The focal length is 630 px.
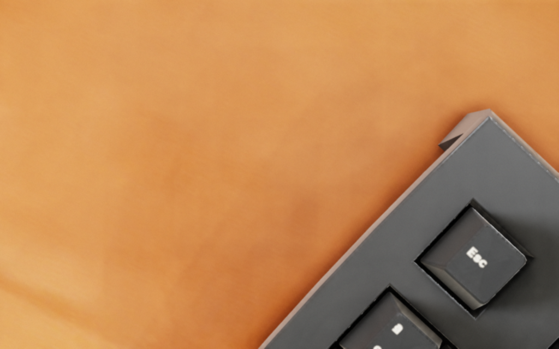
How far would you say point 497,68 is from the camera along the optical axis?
177 millimetres

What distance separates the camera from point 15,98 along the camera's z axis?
0.568 feet

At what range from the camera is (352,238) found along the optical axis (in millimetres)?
176

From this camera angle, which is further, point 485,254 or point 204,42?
point 204,42

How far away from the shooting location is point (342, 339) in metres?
0.16

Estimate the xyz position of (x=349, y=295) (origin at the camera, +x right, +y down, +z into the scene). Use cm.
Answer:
(1.7, 2.9, 15.1)

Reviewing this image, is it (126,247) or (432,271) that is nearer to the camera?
(432,271)

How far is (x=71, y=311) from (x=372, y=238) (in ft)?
0.28

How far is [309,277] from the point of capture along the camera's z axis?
6.91 inches

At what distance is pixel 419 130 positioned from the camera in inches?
6.93

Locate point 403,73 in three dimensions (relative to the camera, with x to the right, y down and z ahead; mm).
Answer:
(35, -28, 176)

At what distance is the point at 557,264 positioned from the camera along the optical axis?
5.88 inches

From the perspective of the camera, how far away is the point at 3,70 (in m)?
0.17

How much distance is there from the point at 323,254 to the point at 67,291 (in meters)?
0.07

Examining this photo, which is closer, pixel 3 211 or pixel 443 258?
pixel 443 258

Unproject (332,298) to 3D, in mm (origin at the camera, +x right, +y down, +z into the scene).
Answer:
(13, 30, 152)

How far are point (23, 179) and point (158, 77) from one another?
47 mm

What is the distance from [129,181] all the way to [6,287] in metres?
0.04

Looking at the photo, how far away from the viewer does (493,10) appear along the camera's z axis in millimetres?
176

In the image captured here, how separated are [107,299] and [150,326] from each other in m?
0.01

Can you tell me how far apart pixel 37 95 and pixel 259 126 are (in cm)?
6.2
